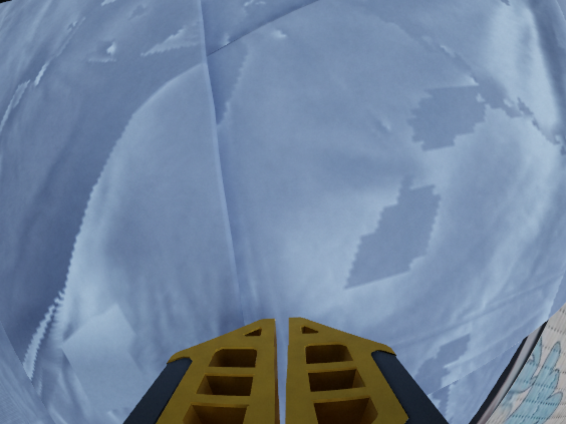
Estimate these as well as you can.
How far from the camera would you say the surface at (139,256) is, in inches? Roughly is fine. 4 inches
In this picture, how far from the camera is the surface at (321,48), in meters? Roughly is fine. 0.10 meters
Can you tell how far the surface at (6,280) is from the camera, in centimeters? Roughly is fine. 10 centimeters
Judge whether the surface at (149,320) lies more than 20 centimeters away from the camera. no
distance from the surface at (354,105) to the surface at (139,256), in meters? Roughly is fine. 0.10 meters
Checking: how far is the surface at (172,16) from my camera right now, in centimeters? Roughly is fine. 11 centimeters
